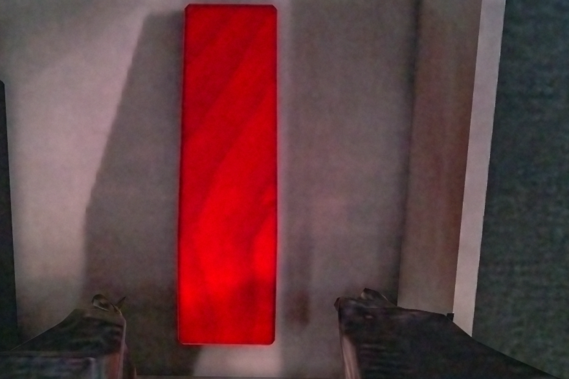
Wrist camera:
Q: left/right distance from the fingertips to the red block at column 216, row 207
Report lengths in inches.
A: 0.1 left
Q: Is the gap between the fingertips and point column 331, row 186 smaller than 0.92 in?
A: No
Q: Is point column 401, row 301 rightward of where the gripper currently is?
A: Yes
